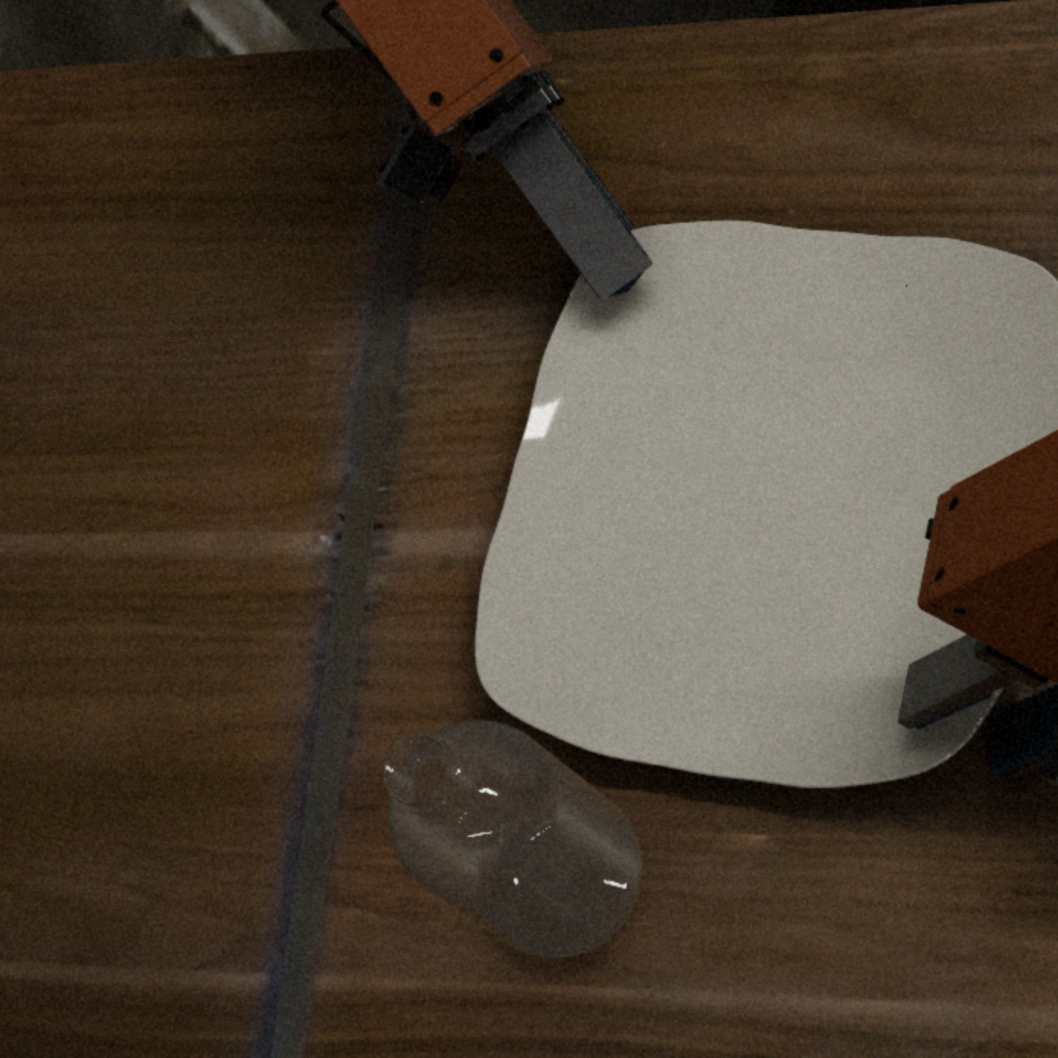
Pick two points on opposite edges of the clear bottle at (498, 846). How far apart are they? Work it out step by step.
Physical span ≈ 6.2 cm
Edge pixels: (452, 906), (564, 763)
Span in pixels = √((564 − 452)² + (906 − 763)²) = 182 px
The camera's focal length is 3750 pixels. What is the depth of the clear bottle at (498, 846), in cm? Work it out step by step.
Depth = focal length × physical span ÷ span in pixels = 3750 × 6.2 ÷ 182 = 127.7 cm
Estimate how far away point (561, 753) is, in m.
1.376
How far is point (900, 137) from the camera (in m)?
1.431
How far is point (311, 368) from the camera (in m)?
1.491
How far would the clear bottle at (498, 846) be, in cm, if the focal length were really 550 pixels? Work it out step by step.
Depth = focal length × physical span ÷ span in pixels = 550 × 6.2 ÷ 182 = 18.7 cm
